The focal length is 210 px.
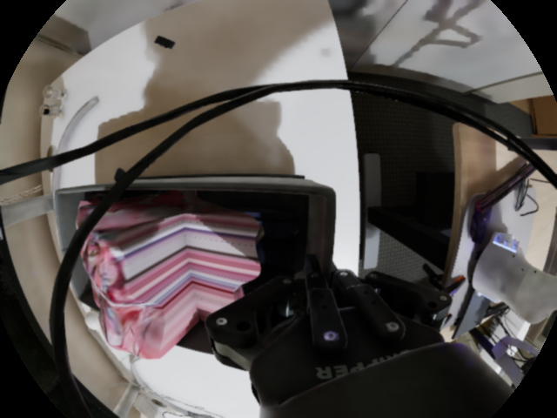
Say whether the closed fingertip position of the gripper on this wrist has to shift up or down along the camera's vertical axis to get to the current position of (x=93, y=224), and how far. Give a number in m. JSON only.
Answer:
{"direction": "up", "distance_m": 0.042}

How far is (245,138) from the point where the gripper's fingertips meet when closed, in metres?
0.194

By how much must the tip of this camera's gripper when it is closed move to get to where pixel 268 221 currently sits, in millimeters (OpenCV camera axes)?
(-43, -33, 50)

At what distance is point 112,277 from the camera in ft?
0.306

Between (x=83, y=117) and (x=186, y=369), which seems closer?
(x=83, y=117)

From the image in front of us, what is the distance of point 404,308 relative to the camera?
101 millimetres

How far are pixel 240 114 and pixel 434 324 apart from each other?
0.301 m

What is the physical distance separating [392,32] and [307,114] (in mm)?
735

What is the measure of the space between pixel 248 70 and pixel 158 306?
0.307 m

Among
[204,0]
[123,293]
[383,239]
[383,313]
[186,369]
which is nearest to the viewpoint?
[383,313]

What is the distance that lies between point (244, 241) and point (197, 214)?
0.134 feet

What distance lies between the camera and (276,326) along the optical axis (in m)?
0.104

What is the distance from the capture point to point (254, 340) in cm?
7.2

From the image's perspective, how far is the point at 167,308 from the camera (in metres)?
0.134

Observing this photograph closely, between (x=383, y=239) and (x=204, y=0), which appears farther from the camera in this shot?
(x=383, y=239)

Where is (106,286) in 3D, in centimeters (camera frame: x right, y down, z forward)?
(-10.8, 4.8, 9.1)

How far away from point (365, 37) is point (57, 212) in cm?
102.4

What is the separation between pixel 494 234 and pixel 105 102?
90.5cm

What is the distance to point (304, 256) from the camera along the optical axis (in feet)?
0.833

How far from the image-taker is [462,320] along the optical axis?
14.36 inches

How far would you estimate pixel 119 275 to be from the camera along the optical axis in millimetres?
96

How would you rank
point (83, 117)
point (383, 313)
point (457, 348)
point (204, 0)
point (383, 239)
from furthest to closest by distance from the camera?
point (383, 239) > point (83, 117) > point (204, 0) > point (383, 313) > point (457, 348)

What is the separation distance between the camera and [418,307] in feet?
0.267

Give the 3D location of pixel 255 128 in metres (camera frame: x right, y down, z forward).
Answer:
(-0.032, -0.111, 0.268)

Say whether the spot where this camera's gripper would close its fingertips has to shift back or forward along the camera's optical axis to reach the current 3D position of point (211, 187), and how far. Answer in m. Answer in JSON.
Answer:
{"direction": "back", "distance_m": 0.049}

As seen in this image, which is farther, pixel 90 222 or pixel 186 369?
pixel 186 369

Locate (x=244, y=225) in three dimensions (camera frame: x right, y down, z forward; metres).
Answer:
(-0.024, 0.012, 0.144)
